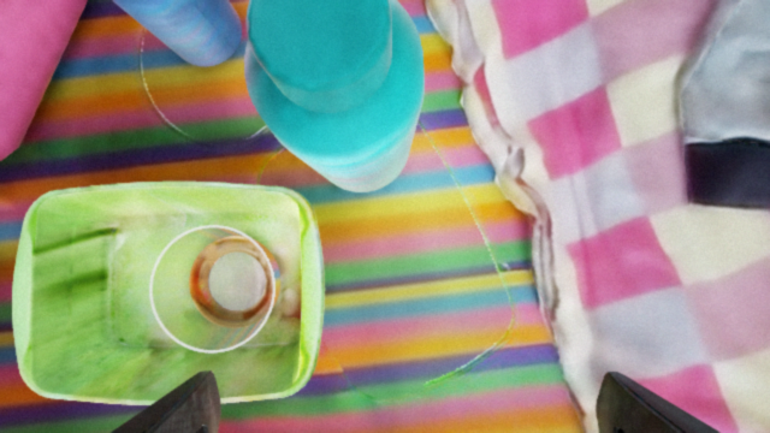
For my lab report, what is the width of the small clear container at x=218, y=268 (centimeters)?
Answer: 11.1cm.
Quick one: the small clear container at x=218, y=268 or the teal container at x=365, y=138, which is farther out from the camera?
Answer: The small clear container.
